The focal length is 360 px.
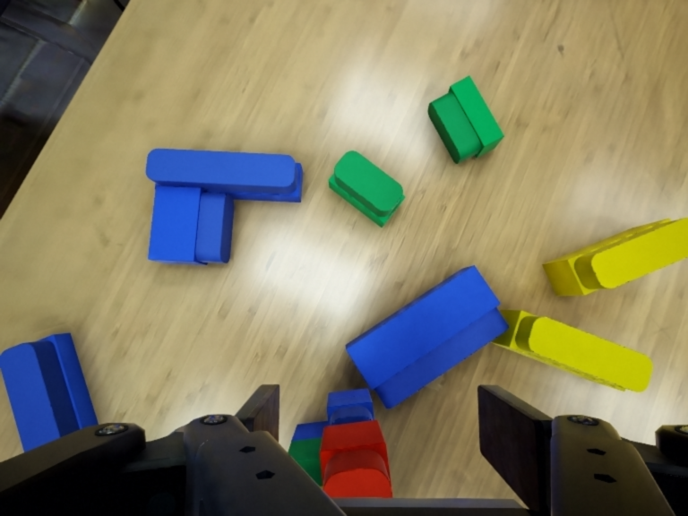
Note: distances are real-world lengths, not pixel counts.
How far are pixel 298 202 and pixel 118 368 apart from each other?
8.52 inches

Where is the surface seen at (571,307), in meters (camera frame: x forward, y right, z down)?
(0.325, 0.206, 0.045)

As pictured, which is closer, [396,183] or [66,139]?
[396,183]

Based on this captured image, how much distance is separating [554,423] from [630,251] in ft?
0.861

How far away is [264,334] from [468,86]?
284 mm

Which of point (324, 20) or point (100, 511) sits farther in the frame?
point (324, 20)

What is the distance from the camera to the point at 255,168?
11.71 inches

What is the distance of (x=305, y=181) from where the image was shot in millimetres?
338

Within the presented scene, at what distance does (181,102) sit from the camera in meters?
0.346

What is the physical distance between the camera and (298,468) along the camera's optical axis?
47 millimetres

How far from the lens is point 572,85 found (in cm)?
35.3

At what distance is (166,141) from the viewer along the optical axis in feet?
1.119

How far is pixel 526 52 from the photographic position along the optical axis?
35.6 cm

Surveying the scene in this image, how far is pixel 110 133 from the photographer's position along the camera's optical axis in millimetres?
342

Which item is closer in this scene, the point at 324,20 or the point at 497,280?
the point at 497,280

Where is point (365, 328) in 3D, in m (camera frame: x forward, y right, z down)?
(0.321, 0.020, 0.063)
